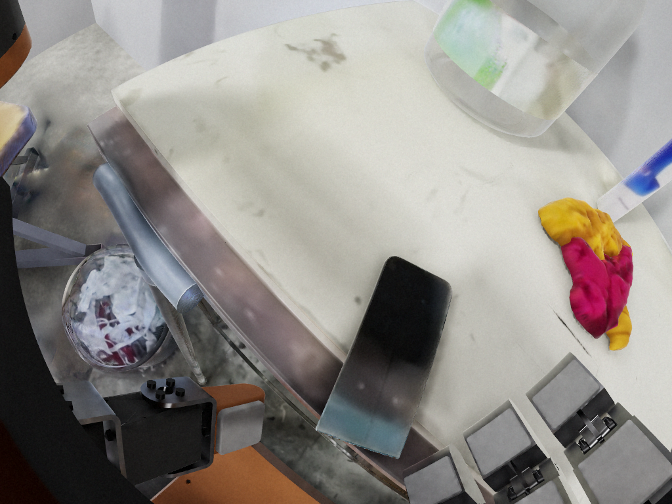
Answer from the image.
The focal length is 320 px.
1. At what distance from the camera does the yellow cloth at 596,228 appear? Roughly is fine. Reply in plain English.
Seen from the camera, the yellow cloth at 596,228 lies at a depth of 22 cm.
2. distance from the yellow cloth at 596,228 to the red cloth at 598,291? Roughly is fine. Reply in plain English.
The vector from the yellow cloth at 596,228 to the red cloth at 598,291 has a length of 7 cm.
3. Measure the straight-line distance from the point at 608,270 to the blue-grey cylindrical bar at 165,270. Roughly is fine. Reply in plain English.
In the real scene, the point at 608,270 and the blue-grey cylindrical bar at 165,270 are separated by 33 cm, point to point.
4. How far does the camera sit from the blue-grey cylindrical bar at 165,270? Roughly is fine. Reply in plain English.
Relative to the camera, the blue-grey cylindrical bar at 165,270 sits at a depth of 17 cm.
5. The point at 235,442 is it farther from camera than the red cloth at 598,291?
no
